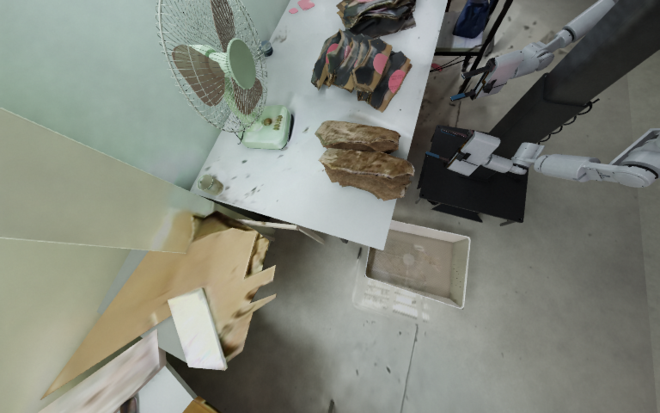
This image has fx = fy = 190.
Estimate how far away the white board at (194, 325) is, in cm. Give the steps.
Real span ≈ 29.4 cm
Edges: (185, 293), (208, 369)
Span in the image = √((208 − 185)² + (369 − 293)²) = 79 px
Distance = focal length × real span / span in the image = 190 × 29.4 / 79 = 70.7 cm
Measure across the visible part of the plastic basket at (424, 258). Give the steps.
Real span ≈ 43.9 cm
Edges: (412, 293), (427, 227)
Span in the image = √((427 − 412)² + (293 − 227)²) = 68 px
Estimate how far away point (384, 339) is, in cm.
128.7
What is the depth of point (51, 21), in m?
0.52
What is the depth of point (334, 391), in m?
1.25
